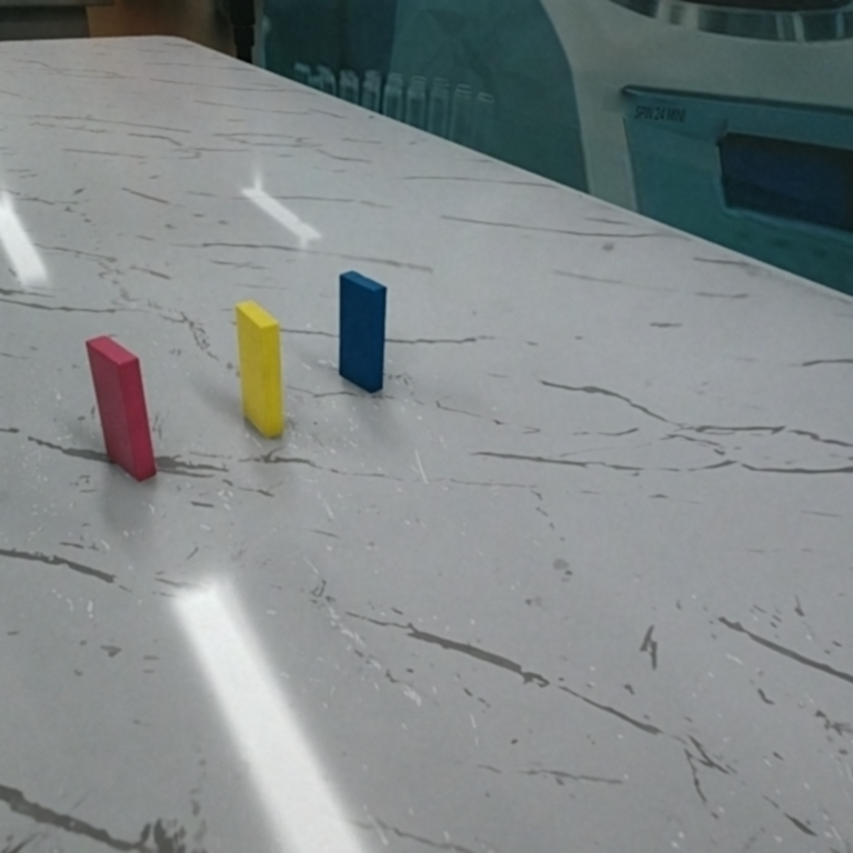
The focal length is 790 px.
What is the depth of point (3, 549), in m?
0.225
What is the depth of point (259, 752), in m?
0.177
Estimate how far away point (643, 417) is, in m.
0.309
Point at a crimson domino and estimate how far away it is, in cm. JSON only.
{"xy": [128, 413], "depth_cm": 23.8}
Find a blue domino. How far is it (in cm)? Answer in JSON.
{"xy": [364, 341], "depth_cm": 29.7}
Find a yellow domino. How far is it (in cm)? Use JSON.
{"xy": [254, 318], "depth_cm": 25.9}
